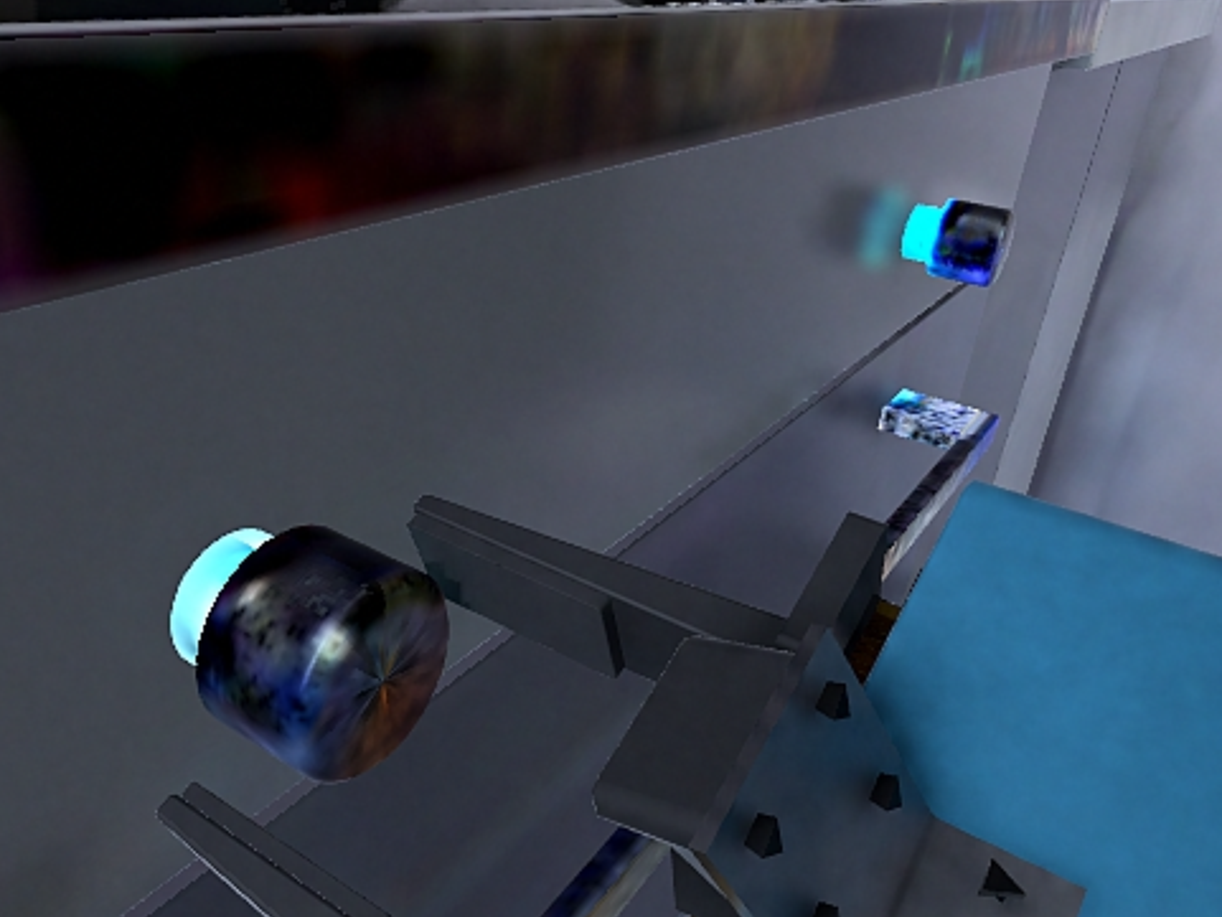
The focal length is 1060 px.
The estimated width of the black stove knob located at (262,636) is 4.9 centimeters.
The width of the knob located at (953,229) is 4.6 centimeters.
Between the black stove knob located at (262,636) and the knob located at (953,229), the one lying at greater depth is the knob.
